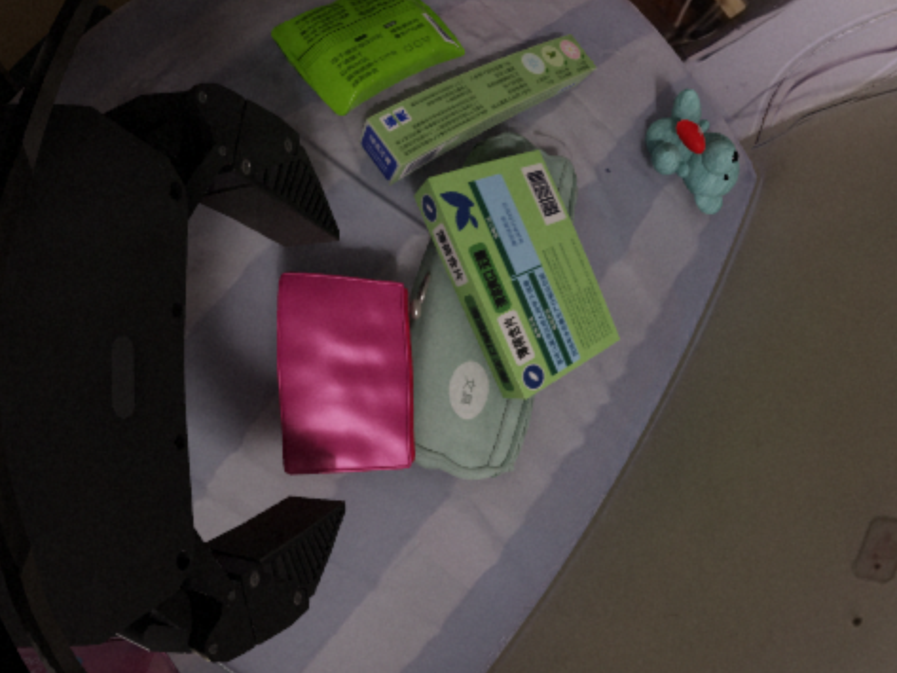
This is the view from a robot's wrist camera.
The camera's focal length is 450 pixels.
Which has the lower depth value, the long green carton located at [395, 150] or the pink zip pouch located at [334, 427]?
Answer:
In the depth comparison of the long green carton located at [395, 150] and the pink zip pouch located at [334, 427], the closer one is the pink zip pouch.
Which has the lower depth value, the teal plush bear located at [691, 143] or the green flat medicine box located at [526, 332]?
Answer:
In the depth comparison of the teal plush bear located at [691, 143] and the green flat medicine box located at [526, 332], the closer one is the green flat medicine box.
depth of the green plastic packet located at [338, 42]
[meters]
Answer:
The green plastic packet located at [338, 42] is at a depth of 0.224 m.
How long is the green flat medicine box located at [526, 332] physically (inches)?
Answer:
Along its longest axis, the green flat medicine box located at [526, 332] measures 4.8 in.
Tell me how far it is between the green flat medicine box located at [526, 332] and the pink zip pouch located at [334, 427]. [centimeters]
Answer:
The vector from the green flat medicine box located at [526, 332] to the pink zip pouch located at [334, 427] has a length of 10.7 cm.
